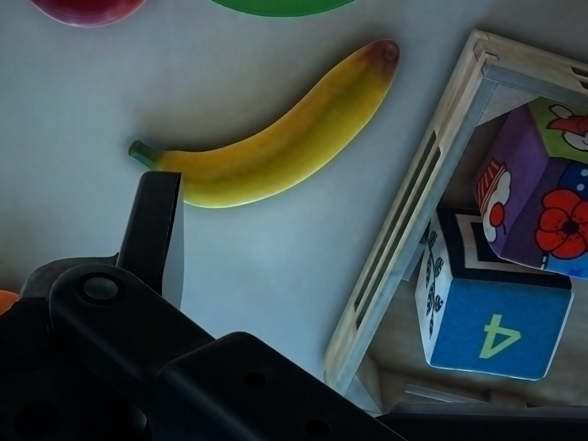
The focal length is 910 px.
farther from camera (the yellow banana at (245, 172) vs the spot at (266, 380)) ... The yellow banana at (245, 172).
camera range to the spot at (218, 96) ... 22.6 inches.
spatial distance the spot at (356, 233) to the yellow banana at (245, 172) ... 4.3 inches.
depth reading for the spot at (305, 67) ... 22.2 inches.
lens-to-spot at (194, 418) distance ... 3.6 inches.
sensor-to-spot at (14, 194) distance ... 24.2 inches.
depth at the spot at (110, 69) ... 22.2 inches.
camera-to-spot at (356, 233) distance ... 24.9 inches.
